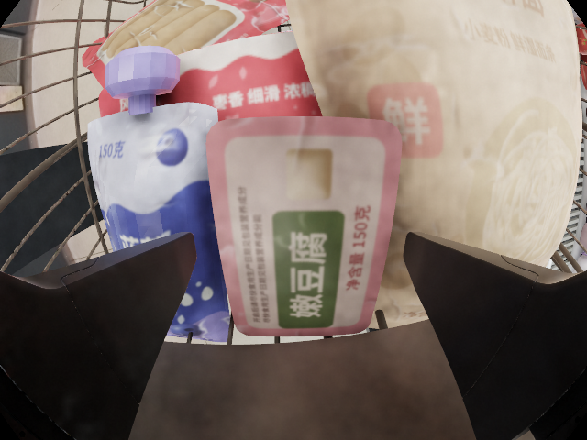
How far from the camera would you say the small tub at column 339, row 173 is? Roughly is fine. Tell me briefly. Answer: Its depth is about 7 centimeters.
Estimate how far the spot at column 143, row 36 lies from the small tub at column 339, row 173 in the physical scene. Roughly is fine. Tell me briefly. Answer: ~19 centimeters
Based on this photo, what's the distance between the spot at column 175, row 318 and the spot at column 347, row 331? Roughly is fine. Tell me briefly. Answer: Best guess: 8 centimeters.
The spot at column 496, row 226: more than 4 centimeters from the lens or not? Answer: yes
What's the range from the camera to the spot at column 437, row 127? Roughly is fine. Tell me briefly. Answer: 7 centimeters.
Find the depth of the spot at column 143, row 36. Roughly is fine. Tell me briefly. Answer: Its depth is about 12 centimeters.
I'd like the distance from the camera to the spot at column 347, row 331. Roughly is fine. Tell me briefly. Answer: It's roughly 10 centimeters from the lens.
